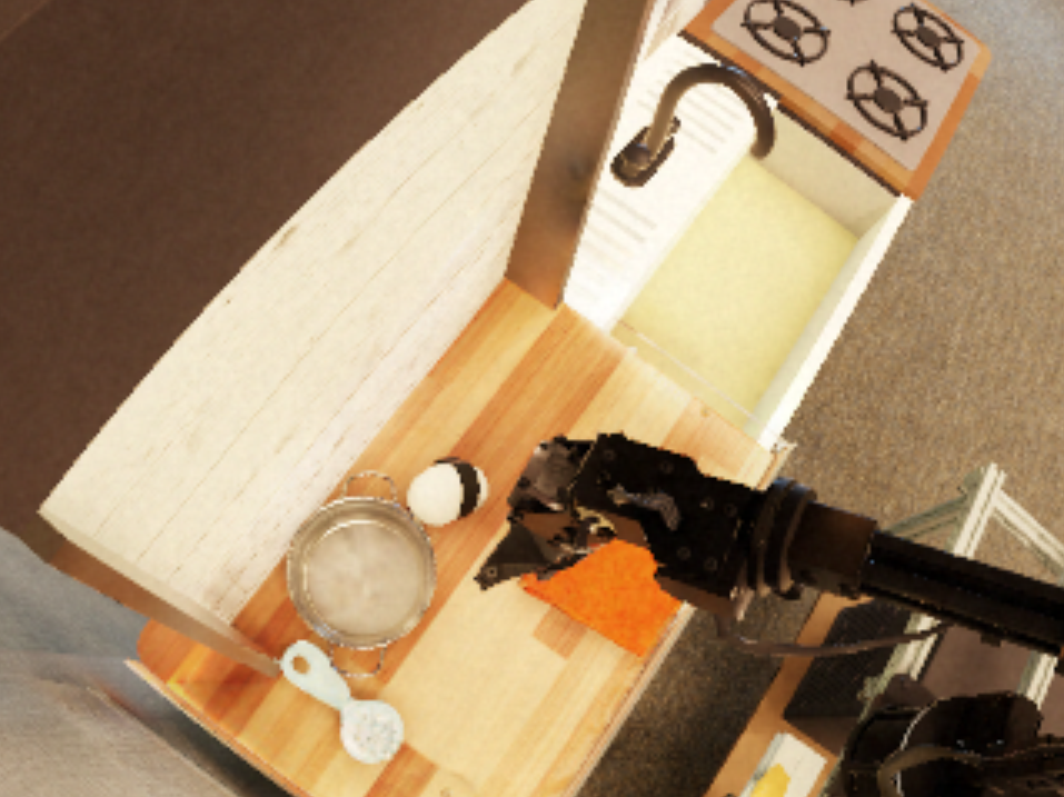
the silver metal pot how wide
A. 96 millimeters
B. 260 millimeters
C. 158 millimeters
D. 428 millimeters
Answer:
A. 96 millimeters
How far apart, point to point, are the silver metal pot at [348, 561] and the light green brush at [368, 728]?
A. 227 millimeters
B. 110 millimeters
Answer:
B. 110 millimeters
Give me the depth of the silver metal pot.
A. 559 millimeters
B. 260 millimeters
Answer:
A. 559 millimeters
